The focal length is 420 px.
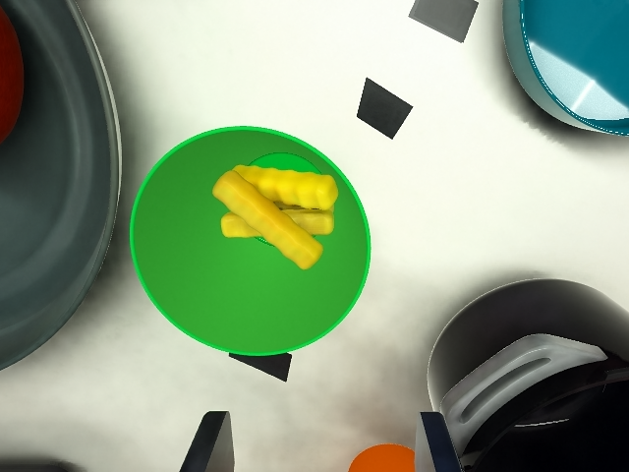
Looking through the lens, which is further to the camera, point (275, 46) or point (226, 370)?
point (226, 370)

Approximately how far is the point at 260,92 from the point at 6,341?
0.587 feet

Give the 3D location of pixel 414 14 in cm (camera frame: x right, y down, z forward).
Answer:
(4.5, -9.9, 18.4)

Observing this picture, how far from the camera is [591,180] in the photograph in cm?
19.9

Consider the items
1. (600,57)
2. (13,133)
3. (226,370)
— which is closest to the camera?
(600,57)

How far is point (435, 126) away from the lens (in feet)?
0.646

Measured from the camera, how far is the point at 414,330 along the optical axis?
0.751 feet

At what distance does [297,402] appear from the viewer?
0.810ft

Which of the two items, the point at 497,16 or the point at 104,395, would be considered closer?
the point at 497,16

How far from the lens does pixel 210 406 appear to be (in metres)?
0.251

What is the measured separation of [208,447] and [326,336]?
0.136 m

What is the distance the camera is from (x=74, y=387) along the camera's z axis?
0.253 metres

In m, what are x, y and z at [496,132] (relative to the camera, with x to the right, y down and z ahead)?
(0.088, -0.050, 0.196)

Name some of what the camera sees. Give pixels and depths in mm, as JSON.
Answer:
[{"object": "yellow fry", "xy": [245, 192], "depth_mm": 171}]

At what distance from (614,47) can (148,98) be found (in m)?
0.215

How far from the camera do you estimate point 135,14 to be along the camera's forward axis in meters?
0.192

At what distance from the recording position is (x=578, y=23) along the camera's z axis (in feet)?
0.583

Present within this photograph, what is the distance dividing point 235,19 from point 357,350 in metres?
0.179
